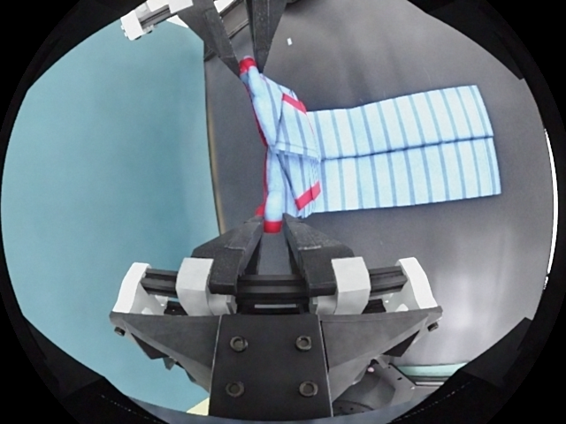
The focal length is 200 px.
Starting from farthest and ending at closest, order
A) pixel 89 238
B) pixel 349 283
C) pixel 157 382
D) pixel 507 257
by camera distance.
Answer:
1. pixel 157 382
2. pixel 89 238
3. pixel 507 257
4. pixel 349 283

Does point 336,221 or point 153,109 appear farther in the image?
point 153,109

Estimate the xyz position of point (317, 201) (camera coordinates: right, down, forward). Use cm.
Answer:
(5.0, -1.5, 29.5)

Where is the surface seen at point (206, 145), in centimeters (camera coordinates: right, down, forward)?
(-19.9, -17.3, 48.1)

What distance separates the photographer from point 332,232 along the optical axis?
1.083 feet

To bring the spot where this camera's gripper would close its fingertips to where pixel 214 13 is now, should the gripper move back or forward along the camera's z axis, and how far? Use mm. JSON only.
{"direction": "back", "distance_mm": 86}

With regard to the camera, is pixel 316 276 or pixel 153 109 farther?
pixel 153 109

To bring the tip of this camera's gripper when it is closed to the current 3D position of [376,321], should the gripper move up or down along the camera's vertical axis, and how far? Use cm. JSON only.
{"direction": "down", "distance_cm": 3.2}

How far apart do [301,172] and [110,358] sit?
52.4 cm

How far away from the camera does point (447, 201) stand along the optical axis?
0.217m

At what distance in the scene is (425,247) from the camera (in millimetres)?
243

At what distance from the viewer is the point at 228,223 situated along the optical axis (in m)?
0.485

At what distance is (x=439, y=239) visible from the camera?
229 mm

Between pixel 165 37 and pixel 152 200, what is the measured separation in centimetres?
50.9

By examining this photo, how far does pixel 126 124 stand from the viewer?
13.04 inches

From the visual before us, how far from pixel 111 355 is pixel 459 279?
66.3 centimetres

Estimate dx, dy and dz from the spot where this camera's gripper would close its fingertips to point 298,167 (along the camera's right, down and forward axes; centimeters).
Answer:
(2.3, -4.9, 3.6)

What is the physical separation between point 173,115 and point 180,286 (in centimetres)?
51.8

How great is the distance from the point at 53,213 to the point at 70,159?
0.111m

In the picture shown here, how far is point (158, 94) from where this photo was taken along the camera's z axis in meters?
0.392

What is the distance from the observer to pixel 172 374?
33.9cm

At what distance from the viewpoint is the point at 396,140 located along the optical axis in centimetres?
24.2

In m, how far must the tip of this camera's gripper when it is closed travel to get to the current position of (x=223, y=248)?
0.077

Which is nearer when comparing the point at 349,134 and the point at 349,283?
the point at 349,283

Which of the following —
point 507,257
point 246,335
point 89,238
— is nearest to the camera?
point 246,335

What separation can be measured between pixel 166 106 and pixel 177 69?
0.139 metres

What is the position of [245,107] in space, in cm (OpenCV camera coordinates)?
(-8.5, -23.6, 40.9)
